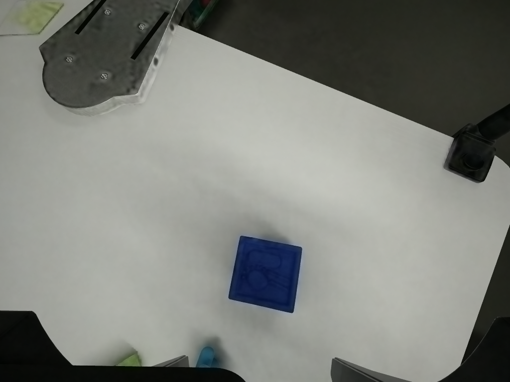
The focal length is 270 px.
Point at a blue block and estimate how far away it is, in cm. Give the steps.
Position in the image: (274, 286)
Edge pixels: (260, 306), (273, 241)
Size in the image = √((273 - 260)² + (306 - 241)²) = 66 px
Physical size ≈ 5.3 cm
Distance = focal length · physical size / size in the image = 270 · 5.3 / 66 = 21.7 cm
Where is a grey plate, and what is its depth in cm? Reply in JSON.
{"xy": [109, 40], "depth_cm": 41.2}
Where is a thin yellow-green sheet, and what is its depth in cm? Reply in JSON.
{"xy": [27, 22], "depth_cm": 46.1}
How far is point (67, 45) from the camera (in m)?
0.42
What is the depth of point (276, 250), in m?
0.23
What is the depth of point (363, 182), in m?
0.35
